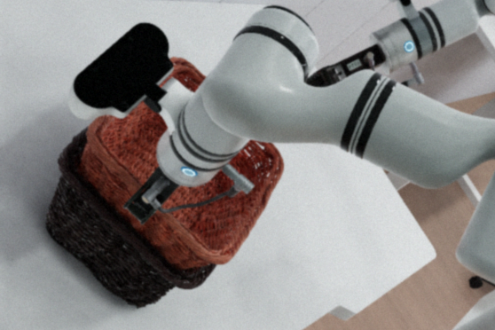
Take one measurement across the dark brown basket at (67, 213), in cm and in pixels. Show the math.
True size ≈ 17.2 cm
Edge pixels: (60, 171), (169, 289)
Size in the image = √((169 - 60)² + (289 - 171)²) = 161 px
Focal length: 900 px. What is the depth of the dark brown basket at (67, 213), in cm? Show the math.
Depth = focal length · true size / size in the image = 900 · 17.2 / 161 = 96.1 cm
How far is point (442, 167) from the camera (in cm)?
59.9
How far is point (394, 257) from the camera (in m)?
1.607
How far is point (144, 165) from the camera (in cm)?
107.7
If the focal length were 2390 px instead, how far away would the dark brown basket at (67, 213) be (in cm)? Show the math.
Depth = focal length · true size / size in the image = 2390 · 17.2 / 161 = 255.3 cm
